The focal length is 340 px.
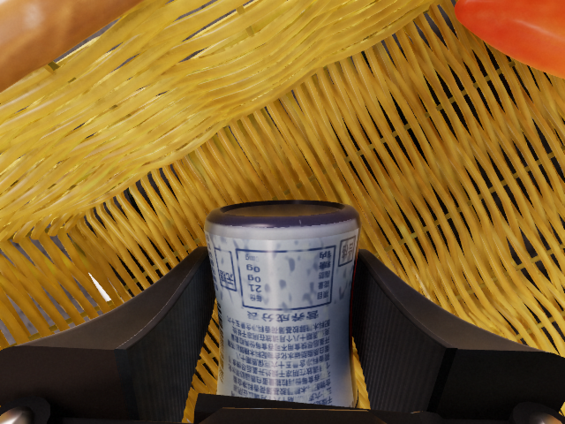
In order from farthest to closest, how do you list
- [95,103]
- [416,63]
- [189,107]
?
[416,63]
[189,107]
[95,103]

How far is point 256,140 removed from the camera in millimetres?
130

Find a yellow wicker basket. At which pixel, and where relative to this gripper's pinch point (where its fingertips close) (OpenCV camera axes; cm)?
(64, 99), offset (-4.9, -4.4, -5.0)

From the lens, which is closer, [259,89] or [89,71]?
[89,71]

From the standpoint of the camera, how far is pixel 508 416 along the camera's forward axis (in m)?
0.062

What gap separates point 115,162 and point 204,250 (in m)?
0.041

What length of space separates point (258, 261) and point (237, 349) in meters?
0.029

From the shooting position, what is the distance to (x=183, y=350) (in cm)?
9.0

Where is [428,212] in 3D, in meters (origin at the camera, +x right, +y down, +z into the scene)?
(0.060, 0.000, 0.142)

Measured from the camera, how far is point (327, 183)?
0.135 meters

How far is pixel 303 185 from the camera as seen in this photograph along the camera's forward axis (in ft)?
0.442

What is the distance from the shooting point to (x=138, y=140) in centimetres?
10.8

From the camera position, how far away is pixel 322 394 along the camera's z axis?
0.313 ft

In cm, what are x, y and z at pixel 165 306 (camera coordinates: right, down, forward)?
(-2.6, 2.1, 7.8)

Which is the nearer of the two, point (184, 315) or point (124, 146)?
point (184, 315)

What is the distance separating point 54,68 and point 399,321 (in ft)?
0.305

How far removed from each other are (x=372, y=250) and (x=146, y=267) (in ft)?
0.301

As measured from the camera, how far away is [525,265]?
0.144 m
